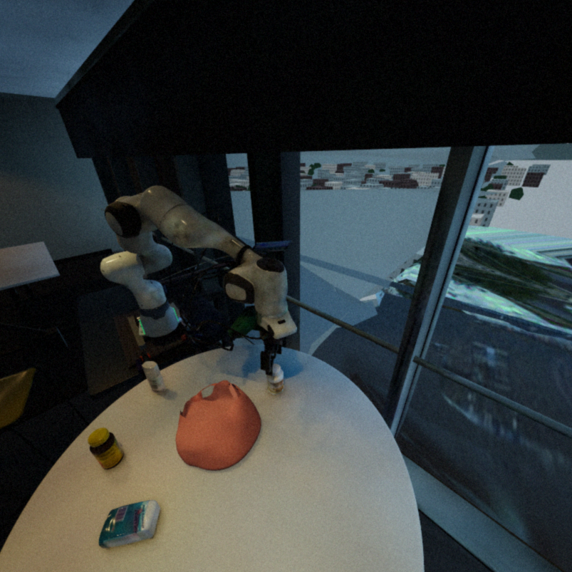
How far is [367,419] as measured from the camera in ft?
2.326

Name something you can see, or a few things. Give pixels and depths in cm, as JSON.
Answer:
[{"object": "orange hollow shell", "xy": [215, 422], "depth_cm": 56.4}]

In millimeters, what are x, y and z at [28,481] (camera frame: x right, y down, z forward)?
(-1577, 1214, 1531)

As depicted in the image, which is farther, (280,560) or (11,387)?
(11,387)

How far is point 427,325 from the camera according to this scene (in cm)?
107.7

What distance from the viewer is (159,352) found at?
3.449 feet

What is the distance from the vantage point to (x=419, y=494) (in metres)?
1.366

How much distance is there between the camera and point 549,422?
80.9 centimetres

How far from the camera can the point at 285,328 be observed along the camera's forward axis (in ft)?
2.019

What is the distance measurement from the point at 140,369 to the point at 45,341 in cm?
53.9

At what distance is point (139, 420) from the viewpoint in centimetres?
73.3

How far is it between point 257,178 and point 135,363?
1097 mm

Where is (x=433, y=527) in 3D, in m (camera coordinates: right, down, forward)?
(0.788, 1.288, 1.249)

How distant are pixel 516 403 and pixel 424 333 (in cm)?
38.3

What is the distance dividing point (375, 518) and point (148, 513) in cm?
47.9

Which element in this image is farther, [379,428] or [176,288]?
[176,288]

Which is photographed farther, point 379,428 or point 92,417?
point 92,417

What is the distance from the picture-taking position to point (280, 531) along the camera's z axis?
1.644ft
